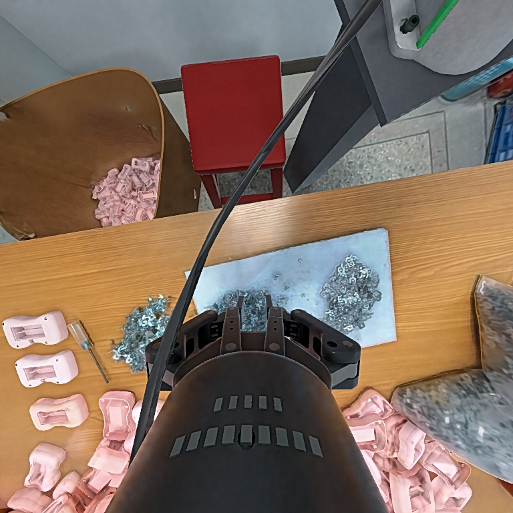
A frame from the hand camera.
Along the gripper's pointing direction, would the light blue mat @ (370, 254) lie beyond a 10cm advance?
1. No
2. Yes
1. No
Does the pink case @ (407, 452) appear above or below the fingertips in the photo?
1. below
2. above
1. below
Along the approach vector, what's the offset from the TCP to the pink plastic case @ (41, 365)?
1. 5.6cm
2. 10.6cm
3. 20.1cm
1. 5.6cm
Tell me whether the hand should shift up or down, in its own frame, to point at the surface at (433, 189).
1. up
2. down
1. up
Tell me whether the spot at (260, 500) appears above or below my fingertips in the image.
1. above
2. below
2. below
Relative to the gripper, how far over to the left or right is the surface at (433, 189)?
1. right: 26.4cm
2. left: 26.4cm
1. right: 26.4cm
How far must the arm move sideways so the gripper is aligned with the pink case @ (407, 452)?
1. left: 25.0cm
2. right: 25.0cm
2. right: 25.0cm
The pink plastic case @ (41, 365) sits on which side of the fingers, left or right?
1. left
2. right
1. left
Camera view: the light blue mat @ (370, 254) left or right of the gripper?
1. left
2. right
2. right
